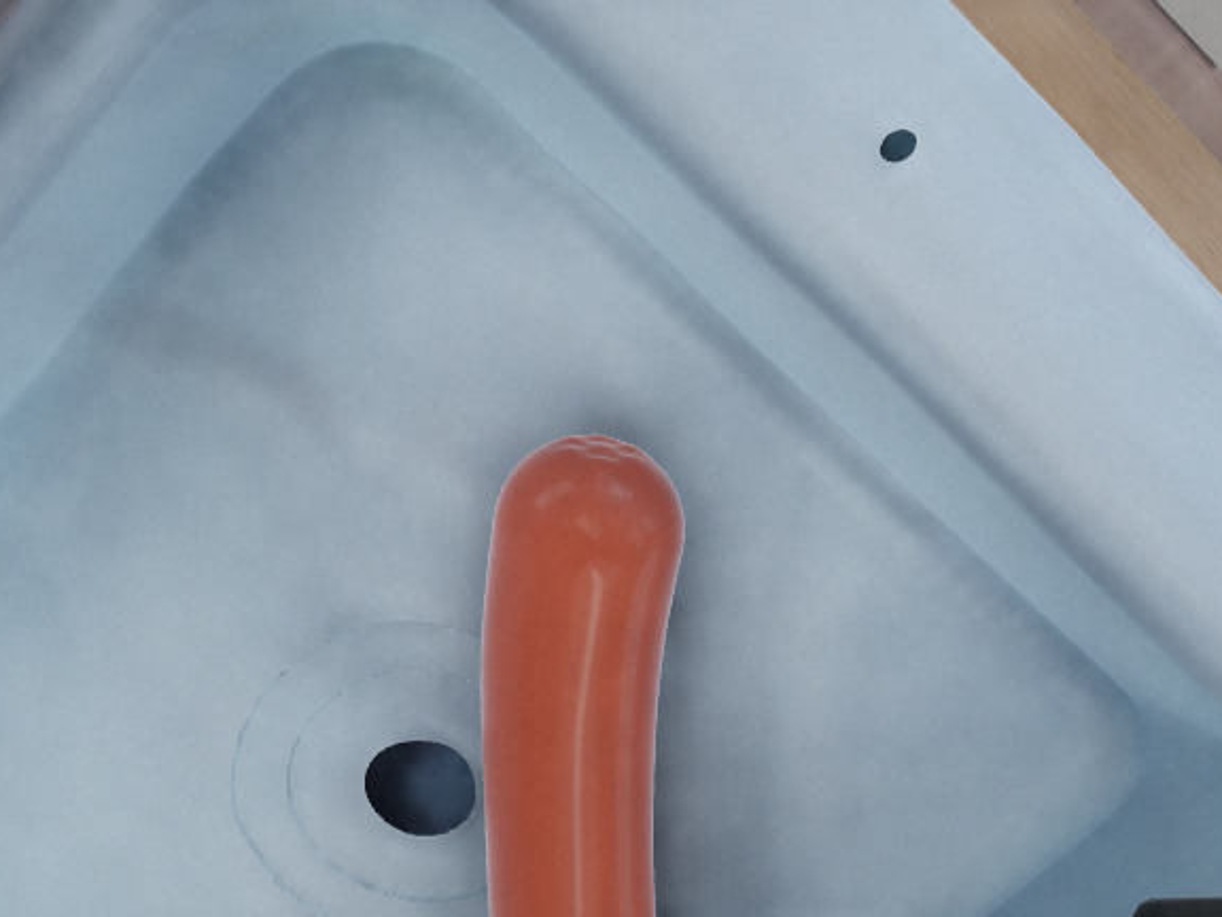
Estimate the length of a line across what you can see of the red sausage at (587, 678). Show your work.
Real span ≈ 2.5 cm
Edge pixels: (482, 670), (659, 684)
Apparent span = √((659 − 482)² + (684 − 670)²) = 178 px
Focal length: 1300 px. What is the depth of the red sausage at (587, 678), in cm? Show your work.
Depth = focal length × real span ÷ apparent span = 1300 × 2.5 ÷ 178 = 18.3 cm
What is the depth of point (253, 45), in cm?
15.0
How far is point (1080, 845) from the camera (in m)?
0.21
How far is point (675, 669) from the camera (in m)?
0.21
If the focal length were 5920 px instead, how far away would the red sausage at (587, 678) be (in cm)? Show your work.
Depth = focal length × real span ÷ apparent span = 5920 × 2.5 ÷ 178 = 83.1 cm
